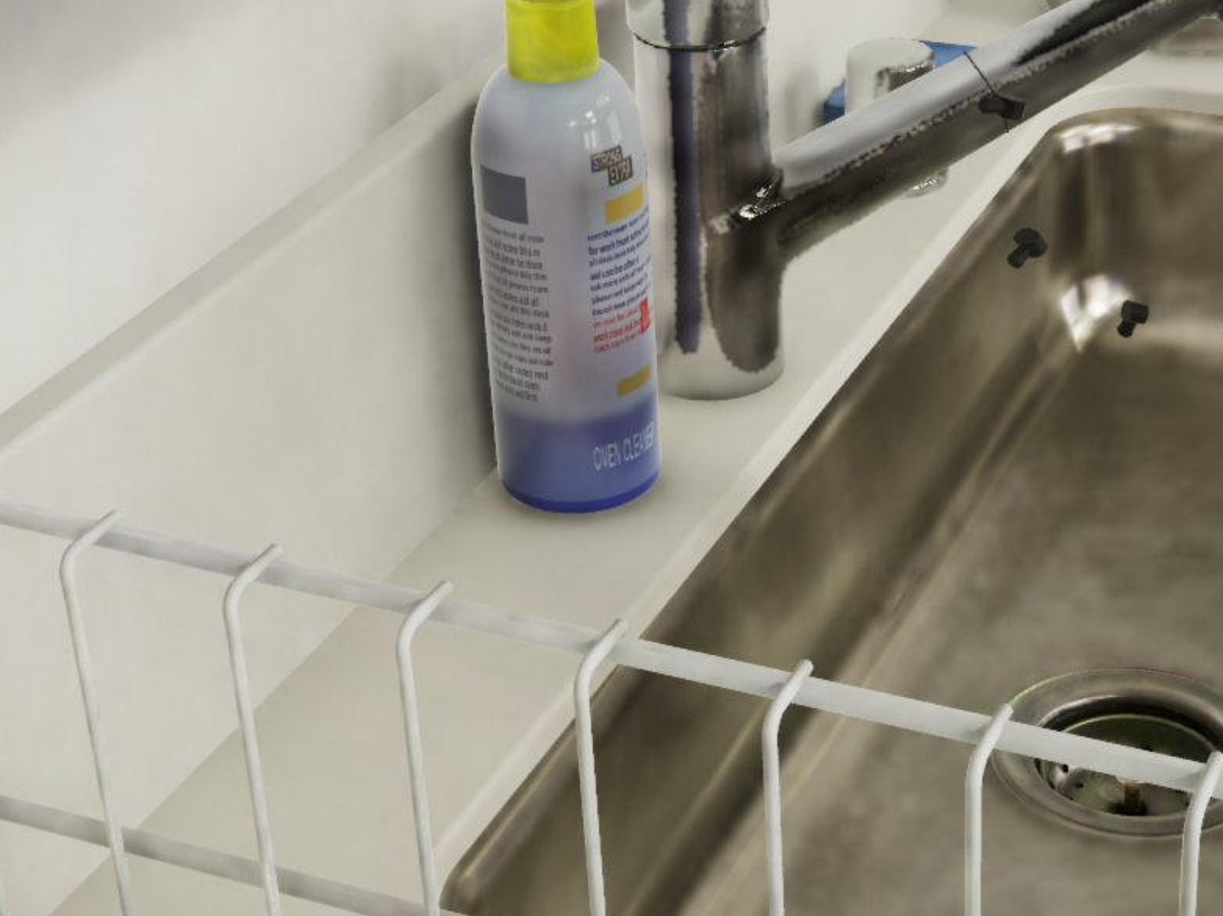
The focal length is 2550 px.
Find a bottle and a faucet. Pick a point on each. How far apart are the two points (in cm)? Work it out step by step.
Bottle: at (595, 361), depth ~ 93.4 cm
Faucet: at (715, 210), depth ~ 100.5 cm
Offset across the image ~ 7.5 cm
Depth offset = 100.5 - 93.4 = 7.1 cm
Straight-line distance = sqrt(offset across the image**2 + depth offset**2) = sqrt(7.5**2 + 7.1**2) = 10.3 cm
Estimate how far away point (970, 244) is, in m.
1.209
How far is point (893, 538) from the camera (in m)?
1.153
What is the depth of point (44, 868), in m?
0.765
